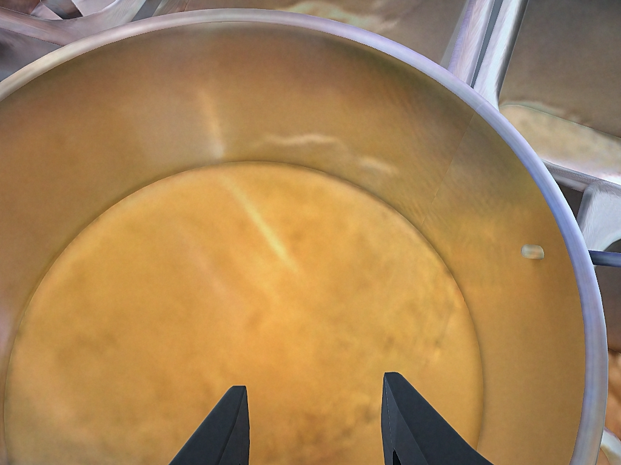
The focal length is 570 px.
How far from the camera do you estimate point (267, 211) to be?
267 millimetres

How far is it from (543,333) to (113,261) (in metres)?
0.178

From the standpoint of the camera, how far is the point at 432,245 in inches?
10.45

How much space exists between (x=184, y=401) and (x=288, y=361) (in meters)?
0.045

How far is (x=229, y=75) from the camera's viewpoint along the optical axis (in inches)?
9.08

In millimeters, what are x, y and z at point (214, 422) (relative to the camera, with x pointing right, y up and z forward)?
(-16, -32, 95)

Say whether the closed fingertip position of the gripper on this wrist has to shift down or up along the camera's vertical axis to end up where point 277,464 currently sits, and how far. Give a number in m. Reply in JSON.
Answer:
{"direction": "down", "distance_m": 0.055}

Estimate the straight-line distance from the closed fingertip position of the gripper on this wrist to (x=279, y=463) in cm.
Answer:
11.8

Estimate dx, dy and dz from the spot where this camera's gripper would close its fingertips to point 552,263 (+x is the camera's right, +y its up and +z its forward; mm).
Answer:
(76, 25, 65)

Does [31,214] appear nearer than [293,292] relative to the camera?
Yes

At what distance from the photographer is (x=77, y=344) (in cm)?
23.9

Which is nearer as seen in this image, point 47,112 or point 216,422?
point 216,422

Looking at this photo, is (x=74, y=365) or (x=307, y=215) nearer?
(x=74, y=365)

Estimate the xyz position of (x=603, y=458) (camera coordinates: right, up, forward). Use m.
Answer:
(0.154, -0.118, 0.299)

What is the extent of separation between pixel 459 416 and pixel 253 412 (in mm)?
83

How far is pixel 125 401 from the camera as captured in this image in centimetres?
22.9

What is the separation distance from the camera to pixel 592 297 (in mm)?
163

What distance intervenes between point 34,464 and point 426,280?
0.576 ft

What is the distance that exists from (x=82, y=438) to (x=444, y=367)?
0.148 metres

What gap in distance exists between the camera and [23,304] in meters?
0.241

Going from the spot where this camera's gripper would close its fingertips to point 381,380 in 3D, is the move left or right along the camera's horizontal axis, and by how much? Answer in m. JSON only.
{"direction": "right", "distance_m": 0.028}

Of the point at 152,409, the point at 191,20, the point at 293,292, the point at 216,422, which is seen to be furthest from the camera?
the point at 293,292

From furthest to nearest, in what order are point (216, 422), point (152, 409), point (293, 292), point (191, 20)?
point (293, 292)
point (152, 409)
point (191, 20)
point (216, 422)

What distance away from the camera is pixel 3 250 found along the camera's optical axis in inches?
8.68

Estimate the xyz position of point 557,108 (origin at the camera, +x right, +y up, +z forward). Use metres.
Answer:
(0.171, 0.086, 0.395)

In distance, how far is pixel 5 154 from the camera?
202 mm

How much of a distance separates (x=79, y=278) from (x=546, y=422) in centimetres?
19.3
